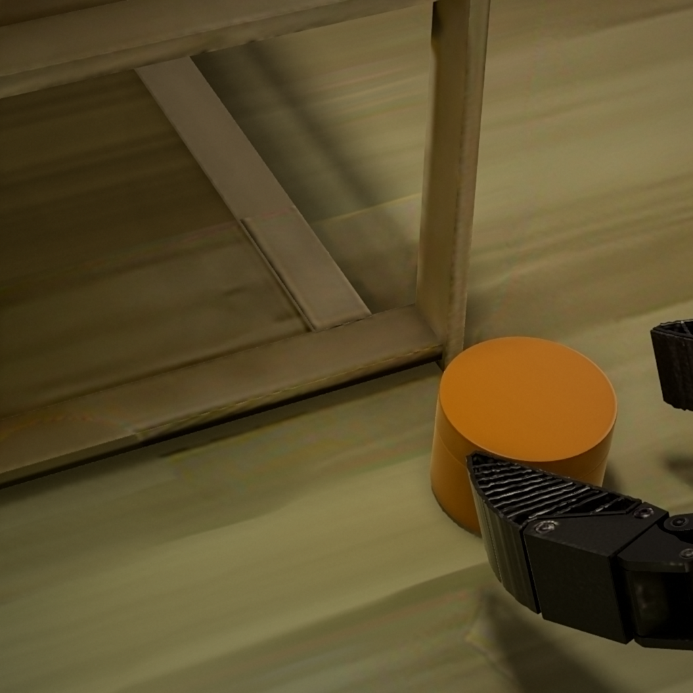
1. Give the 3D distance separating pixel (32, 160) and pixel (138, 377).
11.1 cm
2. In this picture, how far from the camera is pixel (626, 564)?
55.6 cm
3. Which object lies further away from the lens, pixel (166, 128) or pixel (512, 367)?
Pixel (166, 128)
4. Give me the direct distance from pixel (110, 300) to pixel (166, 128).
9.0 cm
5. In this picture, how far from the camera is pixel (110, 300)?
71.4 cm
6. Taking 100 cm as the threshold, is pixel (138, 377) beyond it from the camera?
No
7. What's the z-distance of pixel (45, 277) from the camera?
72.0 cm
